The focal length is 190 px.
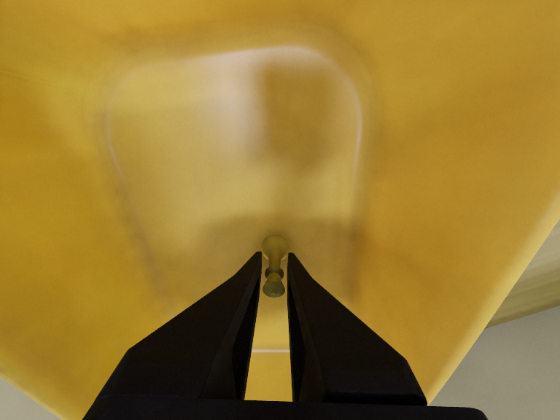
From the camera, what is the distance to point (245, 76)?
86mm

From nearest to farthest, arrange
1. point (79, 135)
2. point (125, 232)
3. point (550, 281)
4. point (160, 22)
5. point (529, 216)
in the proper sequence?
point (529, 216)
point (160, 22)
point (79, 135)
point (125, 232)
point (550, 281)

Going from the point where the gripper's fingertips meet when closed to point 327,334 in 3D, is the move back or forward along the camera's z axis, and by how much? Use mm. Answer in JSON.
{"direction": "back", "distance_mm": 68}

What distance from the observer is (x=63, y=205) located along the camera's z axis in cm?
8.5

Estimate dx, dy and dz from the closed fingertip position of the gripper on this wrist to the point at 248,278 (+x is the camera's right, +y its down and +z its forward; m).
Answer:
(-0.009, -0.003, -0.039)

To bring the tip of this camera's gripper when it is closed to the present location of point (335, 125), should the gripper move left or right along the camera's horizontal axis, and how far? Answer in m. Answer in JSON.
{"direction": "right", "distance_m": 0.030}

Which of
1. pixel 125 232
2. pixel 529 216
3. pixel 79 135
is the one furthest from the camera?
pixel 125 232

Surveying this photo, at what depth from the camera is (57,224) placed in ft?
0.27

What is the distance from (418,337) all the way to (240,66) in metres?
0.14

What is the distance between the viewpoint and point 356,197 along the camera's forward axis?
0.359ft

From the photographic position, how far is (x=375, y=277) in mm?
109

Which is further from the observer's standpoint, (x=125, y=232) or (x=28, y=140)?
(x=125, y=232)

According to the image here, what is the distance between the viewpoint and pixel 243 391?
0.08 metres

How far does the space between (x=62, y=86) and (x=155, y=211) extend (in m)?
0.06

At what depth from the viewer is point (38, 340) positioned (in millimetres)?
78

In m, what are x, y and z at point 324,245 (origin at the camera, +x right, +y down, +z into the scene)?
(0.029, 0.023, 0.126)

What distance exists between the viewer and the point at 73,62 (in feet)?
0.24

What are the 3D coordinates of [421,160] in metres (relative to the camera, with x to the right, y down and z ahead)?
(0.051, -0.018, 0.071)

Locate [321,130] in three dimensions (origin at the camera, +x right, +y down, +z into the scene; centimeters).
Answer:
(2.0, -3.9, 9.5)

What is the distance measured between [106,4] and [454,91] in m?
0.10

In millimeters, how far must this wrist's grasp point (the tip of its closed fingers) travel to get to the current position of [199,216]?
52

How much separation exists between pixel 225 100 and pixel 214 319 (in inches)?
3.48

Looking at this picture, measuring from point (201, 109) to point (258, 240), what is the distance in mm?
78

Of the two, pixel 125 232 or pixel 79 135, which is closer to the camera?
pixel 79 135

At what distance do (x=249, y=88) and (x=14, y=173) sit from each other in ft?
0.31

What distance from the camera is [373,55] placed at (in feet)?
0.24

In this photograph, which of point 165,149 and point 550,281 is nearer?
point 165,149
